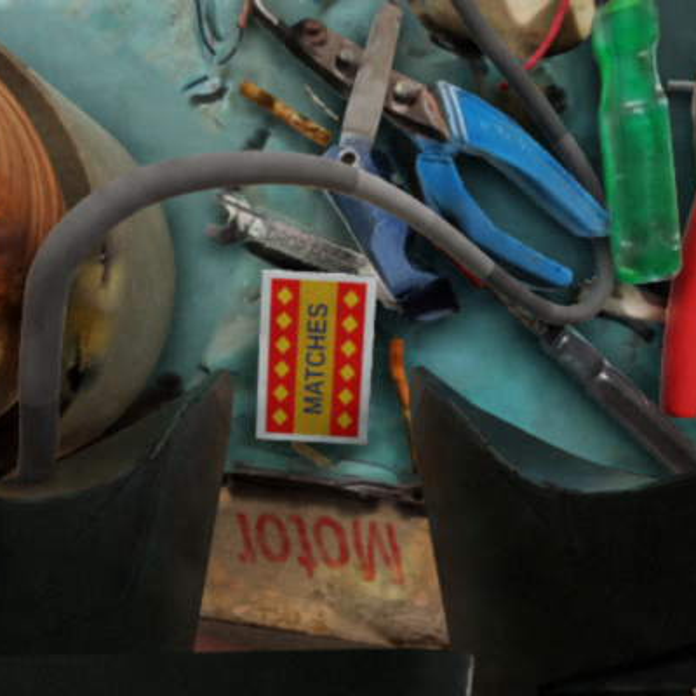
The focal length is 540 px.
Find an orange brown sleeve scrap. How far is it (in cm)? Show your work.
Location: (265, 101)
Edges: (240, 84), (329, 140)
Size in pixels = sqrt((329 - 240)^2 + (140 - 84)^2) = 105 px
Physical size ≈ 3.2 cm
Depth = focal length * physical size / size in pixels = 540 * 3.2 / 105 = 16.5 cm
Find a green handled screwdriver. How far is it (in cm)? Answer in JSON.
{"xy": [622, 112], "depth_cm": 15.3}
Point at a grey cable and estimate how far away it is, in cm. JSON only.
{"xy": [35, 437], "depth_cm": 10.8}
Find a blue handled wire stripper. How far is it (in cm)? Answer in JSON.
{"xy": [434, 107], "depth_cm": 15.9}
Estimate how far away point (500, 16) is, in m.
0.17
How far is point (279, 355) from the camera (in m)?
0.15
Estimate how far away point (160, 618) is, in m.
0.10
